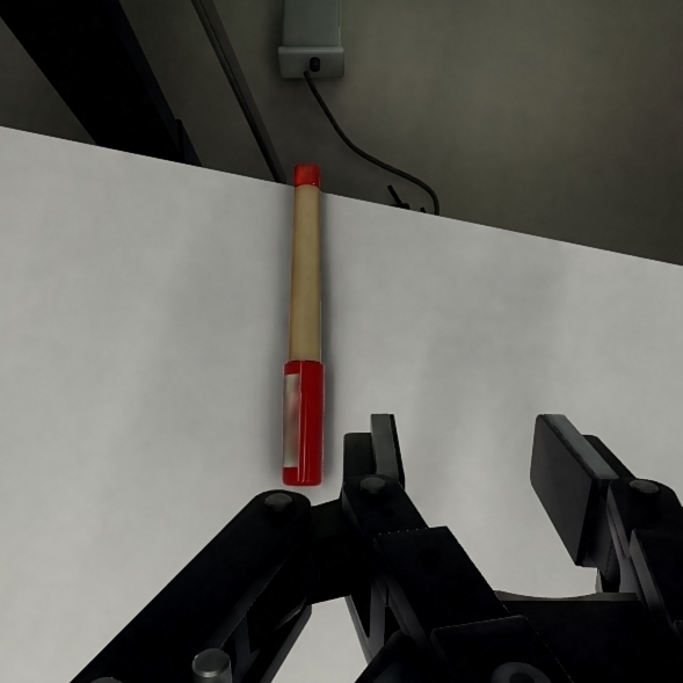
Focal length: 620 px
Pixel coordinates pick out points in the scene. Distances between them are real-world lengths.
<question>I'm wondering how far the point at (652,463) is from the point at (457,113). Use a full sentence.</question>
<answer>Measured in 3D, the distance from the point at (457,113) to the point at (652,463) is 954 mm.</answer>
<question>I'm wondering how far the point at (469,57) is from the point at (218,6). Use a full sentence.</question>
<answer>Measured in 3D, the distance from the point at (218,6) to the point at (469,57) is 463 mm.</answer>
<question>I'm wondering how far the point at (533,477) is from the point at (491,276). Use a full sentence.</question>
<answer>Measured in 3D, the distance from the point at (491,276) to the point at (533,477) is 114 mm.</answer>
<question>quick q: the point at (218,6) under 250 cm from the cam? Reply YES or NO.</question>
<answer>YES</answer>
